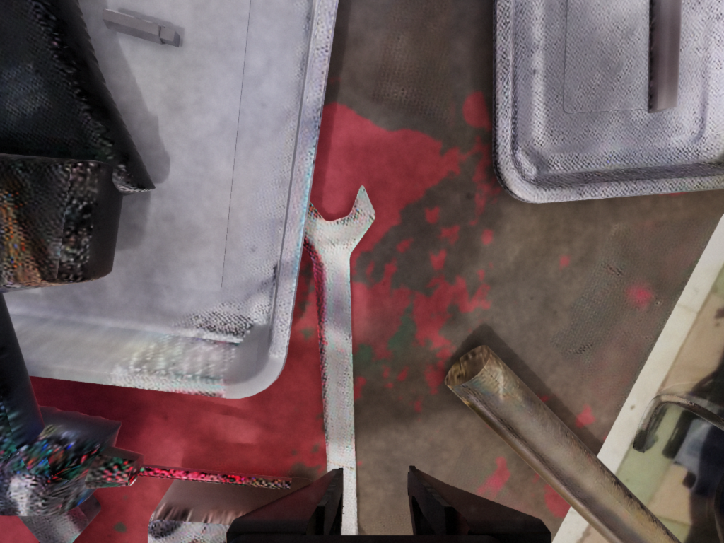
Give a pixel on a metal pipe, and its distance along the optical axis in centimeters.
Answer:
[625,518], 24.1 centimeters

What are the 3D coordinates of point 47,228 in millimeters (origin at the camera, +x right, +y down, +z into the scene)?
(-156, -21, 155)

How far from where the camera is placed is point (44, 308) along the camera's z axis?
0.720 feet

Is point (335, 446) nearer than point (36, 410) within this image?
No

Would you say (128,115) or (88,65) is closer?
(88,65)

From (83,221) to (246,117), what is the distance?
0.11 m

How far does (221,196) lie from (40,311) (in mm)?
151

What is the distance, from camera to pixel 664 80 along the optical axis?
0.21 m

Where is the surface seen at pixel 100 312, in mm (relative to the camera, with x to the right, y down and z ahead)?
(-186, 29, 223)

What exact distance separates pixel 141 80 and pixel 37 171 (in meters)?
0.09

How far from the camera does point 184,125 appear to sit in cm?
20.6

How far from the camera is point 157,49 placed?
199 millimetres

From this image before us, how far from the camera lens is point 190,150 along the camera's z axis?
0.21 m

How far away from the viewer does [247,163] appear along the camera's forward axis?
0.21 meters

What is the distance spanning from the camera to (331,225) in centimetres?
21.6

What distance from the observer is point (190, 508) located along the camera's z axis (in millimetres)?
212

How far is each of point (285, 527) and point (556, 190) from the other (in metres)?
0.23

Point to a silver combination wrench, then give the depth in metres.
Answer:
(340, 447), 0.243 metres

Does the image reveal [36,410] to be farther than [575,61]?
No
